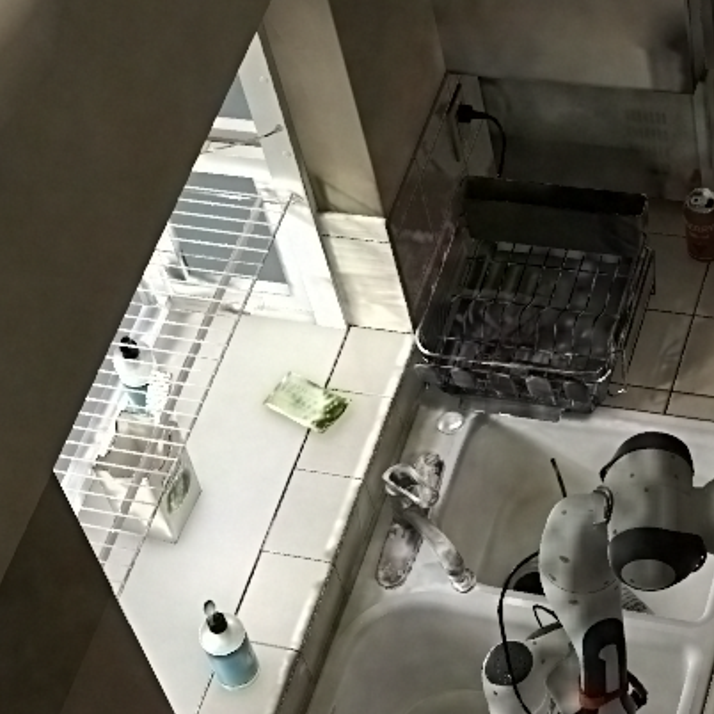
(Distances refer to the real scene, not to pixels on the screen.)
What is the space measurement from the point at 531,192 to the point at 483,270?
0.157 meters

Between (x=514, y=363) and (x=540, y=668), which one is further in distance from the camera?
(x=514, y=363)

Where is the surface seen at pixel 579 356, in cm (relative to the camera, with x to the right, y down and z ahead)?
(35.1, -0.1, 356.1)

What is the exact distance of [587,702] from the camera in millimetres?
3074

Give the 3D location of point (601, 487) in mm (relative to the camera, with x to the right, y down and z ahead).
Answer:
(314, 168, 2901)

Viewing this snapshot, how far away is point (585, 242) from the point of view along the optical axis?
3.661 metres

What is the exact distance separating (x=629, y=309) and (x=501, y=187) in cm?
31.4

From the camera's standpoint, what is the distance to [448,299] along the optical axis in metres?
3.673

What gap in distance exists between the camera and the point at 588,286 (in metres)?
3.690

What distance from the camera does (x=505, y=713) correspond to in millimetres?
3171

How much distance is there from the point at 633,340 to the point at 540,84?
44.8cm

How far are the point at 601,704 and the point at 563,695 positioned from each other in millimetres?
79

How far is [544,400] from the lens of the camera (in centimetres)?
354.3

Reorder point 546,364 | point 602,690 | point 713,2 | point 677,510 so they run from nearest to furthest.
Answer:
point 677,510 < point 602,690 < point 713,2 < point 546,364

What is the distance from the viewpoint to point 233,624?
317.2 centimetres

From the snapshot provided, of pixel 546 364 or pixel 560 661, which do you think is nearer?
pixel 560 661

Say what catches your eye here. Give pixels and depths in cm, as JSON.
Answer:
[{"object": "rust brown soda can", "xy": [698, 222], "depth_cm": 361.4}, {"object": "faucet", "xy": [405, 535], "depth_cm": 345.5}]

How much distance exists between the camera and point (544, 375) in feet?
11.635
